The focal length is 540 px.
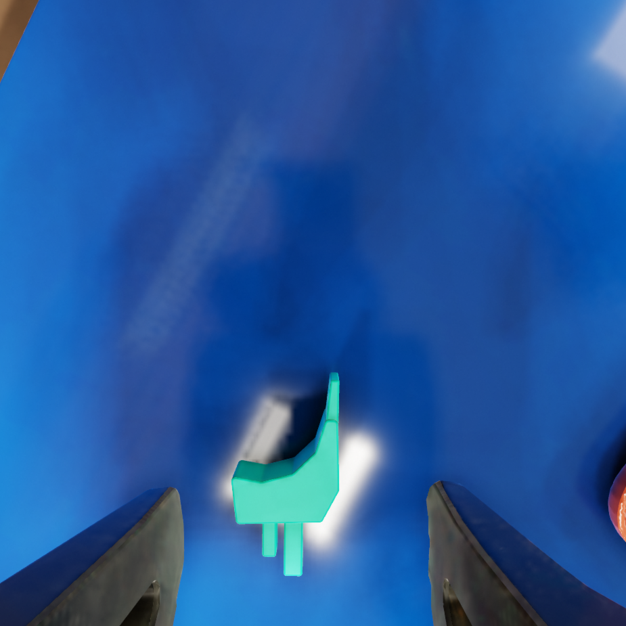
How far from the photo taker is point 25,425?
114 mm

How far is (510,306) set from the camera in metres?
0.11

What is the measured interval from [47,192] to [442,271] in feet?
0.27

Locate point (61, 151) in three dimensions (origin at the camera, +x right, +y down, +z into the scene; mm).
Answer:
(-50, -32, 108)

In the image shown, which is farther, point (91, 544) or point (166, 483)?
point (166, 483)

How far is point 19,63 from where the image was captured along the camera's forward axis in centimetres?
10.7

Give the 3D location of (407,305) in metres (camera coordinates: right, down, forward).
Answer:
(0.019, -0.001, 0.110)

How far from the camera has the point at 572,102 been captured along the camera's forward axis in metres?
0.11

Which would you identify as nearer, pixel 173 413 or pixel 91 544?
pixel 91 544

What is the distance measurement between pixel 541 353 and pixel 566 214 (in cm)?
2.9

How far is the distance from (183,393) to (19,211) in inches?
1.92

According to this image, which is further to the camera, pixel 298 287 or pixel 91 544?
pixel 298 287

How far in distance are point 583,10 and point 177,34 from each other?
0.08m

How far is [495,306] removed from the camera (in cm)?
11.0

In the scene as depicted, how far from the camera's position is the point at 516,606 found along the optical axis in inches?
1.96

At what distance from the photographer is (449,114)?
0.351 ft

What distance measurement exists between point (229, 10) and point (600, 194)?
0.08 metres

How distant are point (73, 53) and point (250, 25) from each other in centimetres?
3.5

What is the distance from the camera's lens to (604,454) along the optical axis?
11.3cm

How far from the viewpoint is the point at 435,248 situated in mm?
109

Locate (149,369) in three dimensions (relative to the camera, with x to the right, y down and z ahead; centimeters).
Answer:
(-3.4, 1.2, 11.2)
